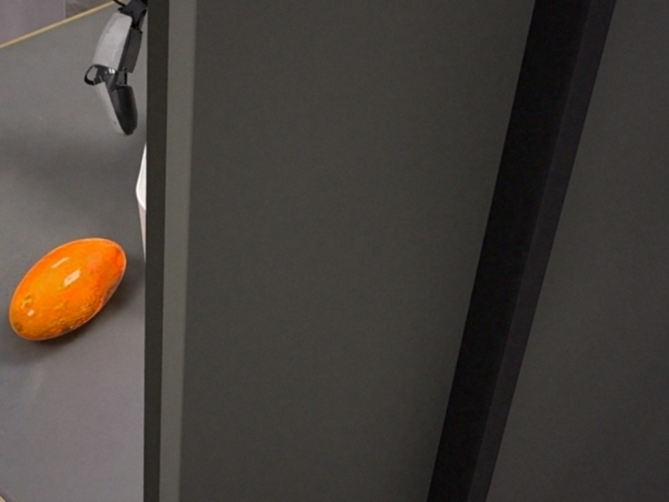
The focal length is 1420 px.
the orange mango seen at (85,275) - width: 6 cm.
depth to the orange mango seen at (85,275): 113 cm.
